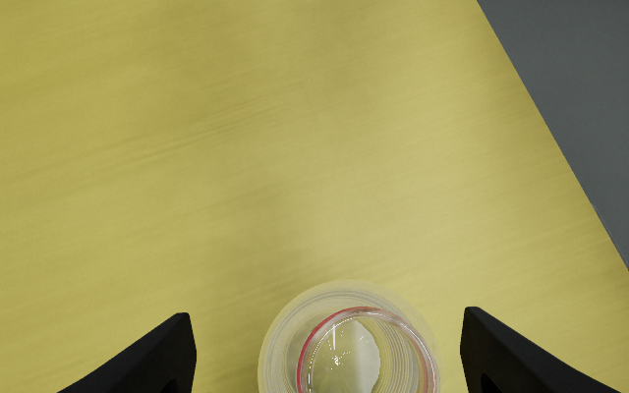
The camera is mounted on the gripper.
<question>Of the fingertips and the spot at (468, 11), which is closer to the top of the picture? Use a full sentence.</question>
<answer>The spot at (468, 11) is closer to the top edge than the fingertips.</answer>
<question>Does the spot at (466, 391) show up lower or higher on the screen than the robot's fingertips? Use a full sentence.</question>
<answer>In the picture, the spot at (466, 391) appears lower than the robot's fingertips.</answer>
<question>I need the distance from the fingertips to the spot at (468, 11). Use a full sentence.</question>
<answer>The Euclidean distance from the gripper fingertips to the spot at (468, 11) is 347 millimetres.</answer>
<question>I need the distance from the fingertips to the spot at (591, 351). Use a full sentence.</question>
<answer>The Euclidean distance from the gripper fingertips to the spot at (591, 351) is 259 millimetres.</answer>
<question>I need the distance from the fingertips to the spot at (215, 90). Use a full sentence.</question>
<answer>The Euclidean distance from the gripper fingertips to the spot at (215, 90) is 294 millimetres.</answer>
